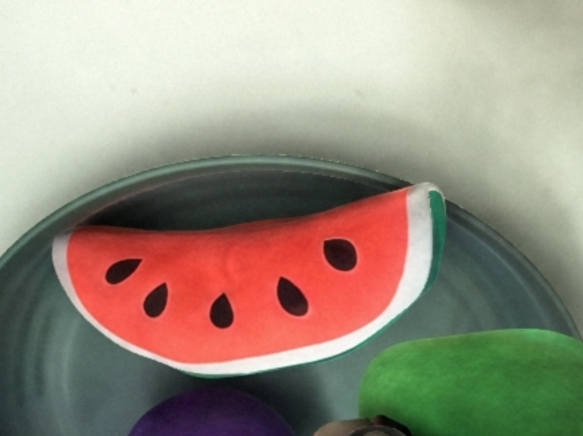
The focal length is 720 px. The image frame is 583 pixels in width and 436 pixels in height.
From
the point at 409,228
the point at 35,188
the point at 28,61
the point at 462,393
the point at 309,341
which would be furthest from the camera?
the point at 35,188

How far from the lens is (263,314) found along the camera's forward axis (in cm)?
23.2

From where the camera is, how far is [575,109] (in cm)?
25.0

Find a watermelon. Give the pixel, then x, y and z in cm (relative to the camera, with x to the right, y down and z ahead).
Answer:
(153, 285), at (-4.5, 2.2, 24.3)

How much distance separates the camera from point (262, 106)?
0.259 m

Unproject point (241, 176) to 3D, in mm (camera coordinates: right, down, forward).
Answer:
(-18, -15, 259)

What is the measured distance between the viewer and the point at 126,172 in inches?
10.79

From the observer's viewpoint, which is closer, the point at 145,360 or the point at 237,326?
the point at 237,326

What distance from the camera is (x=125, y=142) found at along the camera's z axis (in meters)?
0.269

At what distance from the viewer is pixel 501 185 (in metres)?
0.265

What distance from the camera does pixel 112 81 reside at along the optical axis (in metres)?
0.260

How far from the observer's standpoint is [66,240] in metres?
0.250

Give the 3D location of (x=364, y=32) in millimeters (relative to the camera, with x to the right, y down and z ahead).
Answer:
(25, -63, 245)

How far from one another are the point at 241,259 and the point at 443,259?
0.084 meters

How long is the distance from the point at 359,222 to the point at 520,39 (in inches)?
3.48

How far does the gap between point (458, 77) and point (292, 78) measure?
59 mm

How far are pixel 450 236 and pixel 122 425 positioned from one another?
166mm

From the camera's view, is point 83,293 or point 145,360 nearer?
point 83,293
